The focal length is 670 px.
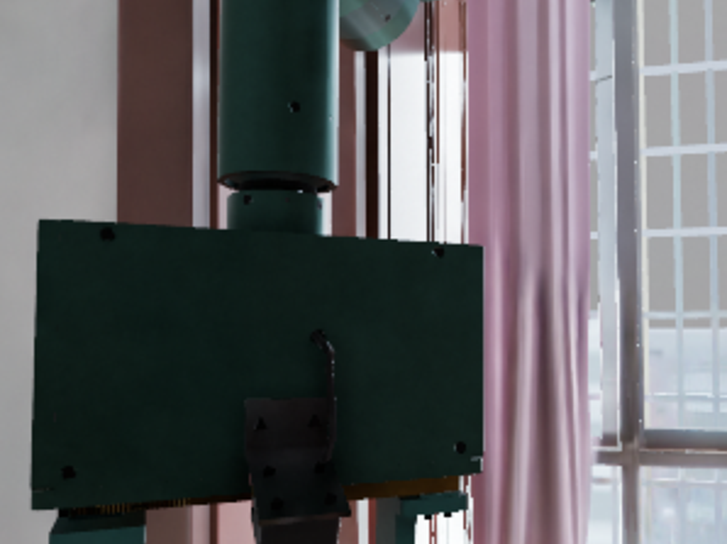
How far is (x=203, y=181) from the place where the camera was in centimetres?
50.7

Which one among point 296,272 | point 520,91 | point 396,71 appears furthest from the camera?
point 520,91

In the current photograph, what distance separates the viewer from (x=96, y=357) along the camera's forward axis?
0.214 meters

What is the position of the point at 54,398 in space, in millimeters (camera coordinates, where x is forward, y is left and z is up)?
(210, 91, -38)

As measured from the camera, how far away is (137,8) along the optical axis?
1.689ft

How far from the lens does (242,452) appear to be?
0.224 m

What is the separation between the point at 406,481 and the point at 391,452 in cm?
1.5

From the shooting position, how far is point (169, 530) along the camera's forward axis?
47.5cm

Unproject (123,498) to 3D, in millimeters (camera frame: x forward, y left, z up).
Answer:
(212, 73, -70)

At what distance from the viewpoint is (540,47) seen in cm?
184.0

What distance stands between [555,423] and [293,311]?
5.195 ft

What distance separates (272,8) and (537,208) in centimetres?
165.3

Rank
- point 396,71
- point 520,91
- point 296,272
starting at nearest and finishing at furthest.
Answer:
point 296,272 → point 396,71 → point 520,91

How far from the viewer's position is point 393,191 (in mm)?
1041

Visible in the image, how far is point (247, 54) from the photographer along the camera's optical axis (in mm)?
241

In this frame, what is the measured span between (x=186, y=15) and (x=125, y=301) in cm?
34.6

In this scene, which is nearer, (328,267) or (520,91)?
(328,267)

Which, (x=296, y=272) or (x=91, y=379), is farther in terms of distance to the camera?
(x=296, y=272)

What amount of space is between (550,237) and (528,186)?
0.486 feet

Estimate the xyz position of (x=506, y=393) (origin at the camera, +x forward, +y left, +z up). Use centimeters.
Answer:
(180.9, -39.6, -33.6)

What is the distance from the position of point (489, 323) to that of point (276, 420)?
5.166 ft

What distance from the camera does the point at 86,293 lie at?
0.215 m
